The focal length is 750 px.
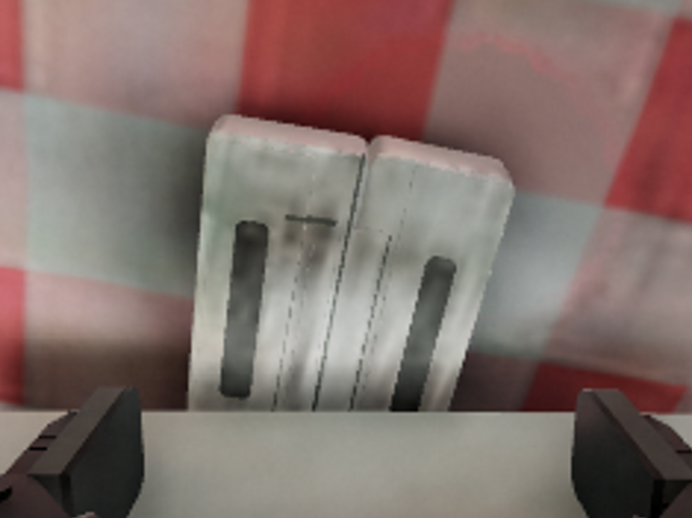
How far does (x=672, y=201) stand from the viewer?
166 millimetres

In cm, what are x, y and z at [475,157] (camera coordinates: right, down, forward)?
(2.7, -2.1, 15.8)

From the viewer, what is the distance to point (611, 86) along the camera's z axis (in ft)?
0.507

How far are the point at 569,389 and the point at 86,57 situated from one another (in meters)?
0.136

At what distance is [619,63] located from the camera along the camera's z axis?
15.3cm

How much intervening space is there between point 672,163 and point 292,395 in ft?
0.320

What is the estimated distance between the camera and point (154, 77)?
15.4 cm

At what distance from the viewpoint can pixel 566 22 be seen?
0.149 m

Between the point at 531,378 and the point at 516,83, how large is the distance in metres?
0.074

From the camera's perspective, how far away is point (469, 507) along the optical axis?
0.144 meters

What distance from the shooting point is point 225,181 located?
0.149 meters

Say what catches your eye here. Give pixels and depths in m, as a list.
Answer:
- white folding stand (372,266): 0.158 m

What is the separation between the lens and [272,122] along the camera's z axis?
0.512 feet

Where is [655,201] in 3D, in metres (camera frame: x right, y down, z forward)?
(0.067, -0.012, 0.166)

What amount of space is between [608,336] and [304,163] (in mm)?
88
